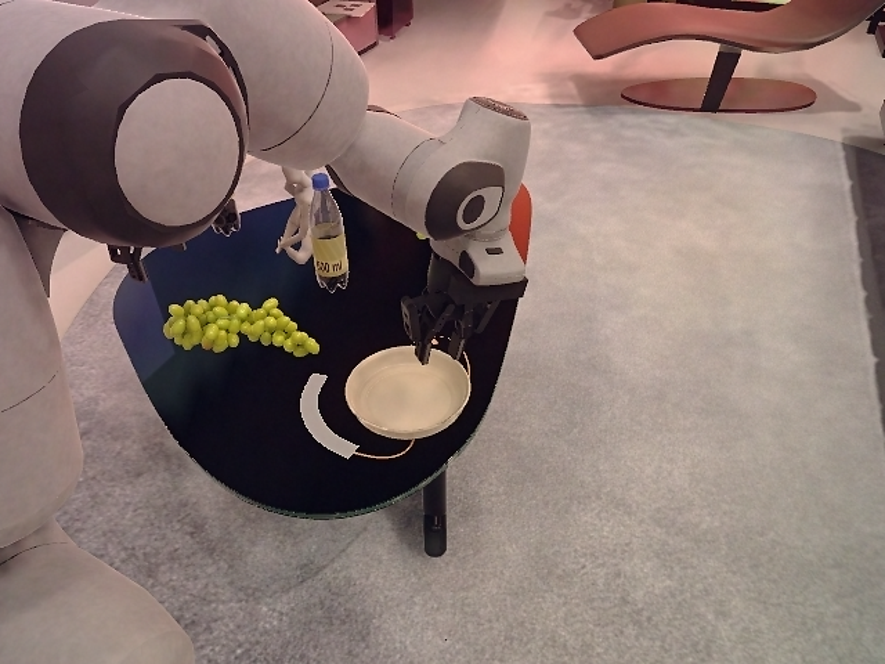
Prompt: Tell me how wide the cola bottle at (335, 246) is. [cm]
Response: Approximately 6.1 cm

